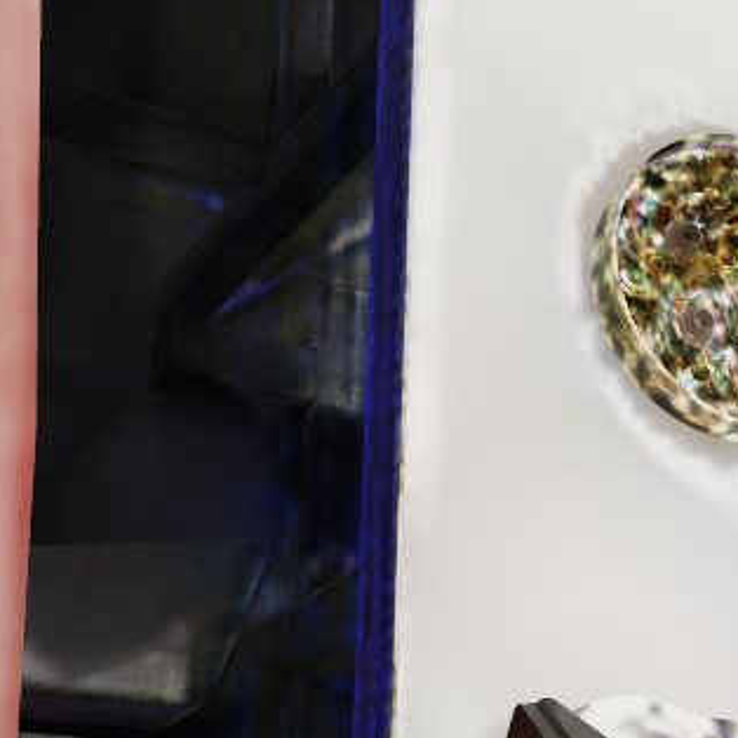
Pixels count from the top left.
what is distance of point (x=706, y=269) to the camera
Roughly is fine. 58 cm
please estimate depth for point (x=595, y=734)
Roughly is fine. 13 cm
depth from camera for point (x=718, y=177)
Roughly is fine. 59 cm
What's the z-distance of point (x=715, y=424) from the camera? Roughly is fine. 57 cm
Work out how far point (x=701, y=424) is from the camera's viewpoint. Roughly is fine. 57 cm
